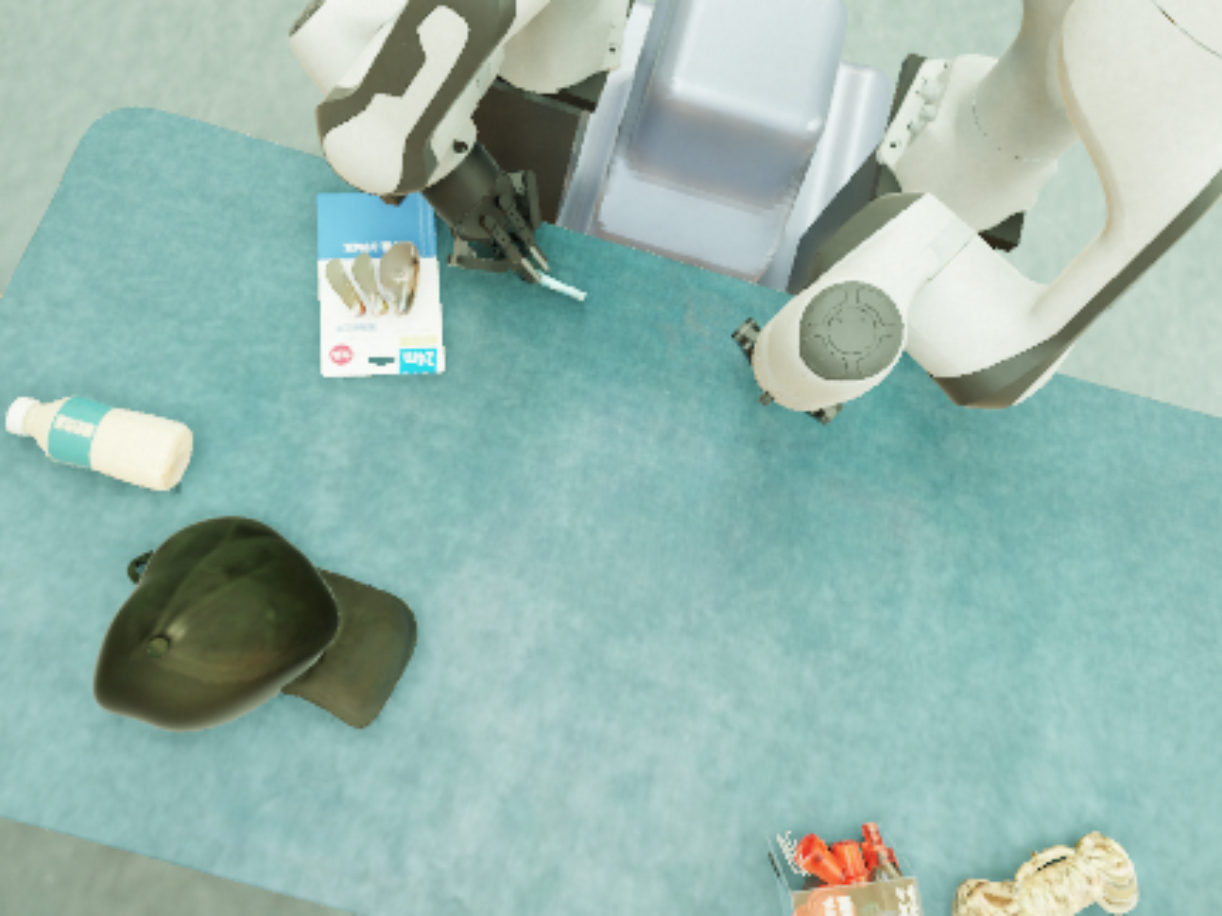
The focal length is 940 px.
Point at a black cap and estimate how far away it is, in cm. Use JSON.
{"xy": [236, 608], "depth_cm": 79.5}
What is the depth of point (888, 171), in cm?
107.1
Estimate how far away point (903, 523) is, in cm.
97.6
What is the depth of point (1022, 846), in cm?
89.6
